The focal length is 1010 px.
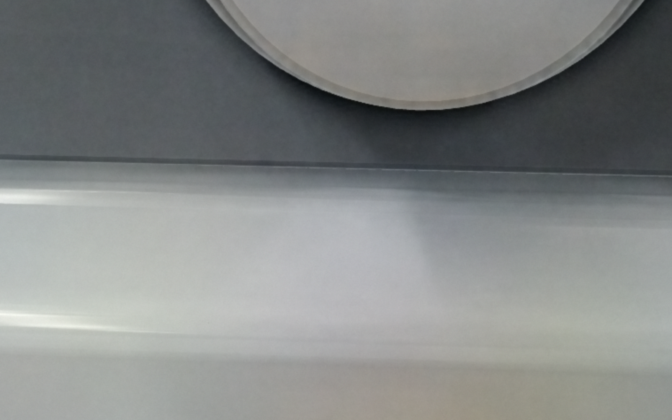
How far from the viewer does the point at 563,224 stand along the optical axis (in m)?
0.112

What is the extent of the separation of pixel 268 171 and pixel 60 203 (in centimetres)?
2.4

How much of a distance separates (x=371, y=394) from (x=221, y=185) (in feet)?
0.096

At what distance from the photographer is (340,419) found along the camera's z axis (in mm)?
108

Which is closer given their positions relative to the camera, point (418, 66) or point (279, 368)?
point (418, 66)

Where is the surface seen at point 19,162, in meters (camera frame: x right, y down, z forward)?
(-0.036, -0.005, 0.115)

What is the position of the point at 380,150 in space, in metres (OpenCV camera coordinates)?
(0.005, -0.006, 0.108)

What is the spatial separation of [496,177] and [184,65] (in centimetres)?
3.6

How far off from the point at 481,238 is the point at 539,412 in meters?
0.020

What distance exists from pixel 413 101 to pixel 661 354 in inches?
1.54

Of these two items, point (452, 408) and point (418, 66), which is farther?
point (452, 408)

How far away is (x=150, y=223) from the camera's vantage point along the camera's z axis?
11.4 cm

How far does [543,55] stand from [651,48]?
0.93 inches

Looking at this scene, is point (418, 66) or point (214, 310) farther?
point (214, 310)

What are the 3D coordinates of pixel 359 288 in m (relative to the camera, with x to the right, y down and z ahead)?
(0.003, 0.008, 0.106)

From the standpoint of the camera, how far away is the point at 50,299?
107mm

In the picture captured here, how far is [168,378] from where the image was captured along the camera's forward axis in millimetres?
106

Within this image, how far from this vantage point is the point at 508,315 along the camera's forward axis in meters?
0.103

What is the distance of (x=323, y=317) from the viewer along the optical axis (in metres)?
0.104

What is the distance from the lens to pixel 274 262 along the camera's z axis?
10.9 cm

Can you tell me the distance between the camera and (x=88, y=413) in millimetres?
110
